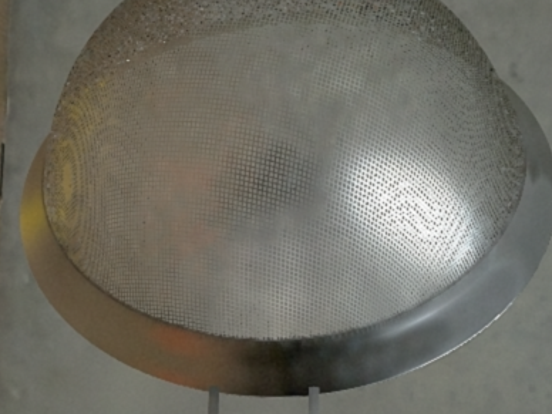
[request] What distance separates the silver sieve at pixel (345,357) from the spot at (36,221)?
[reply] 86 mm
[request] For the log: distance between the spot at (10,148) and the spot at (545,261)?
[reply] 443 mm
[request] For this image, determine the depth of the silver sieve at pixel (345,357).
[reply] 191 mm
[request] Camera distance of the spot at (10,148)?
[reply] 740 mm
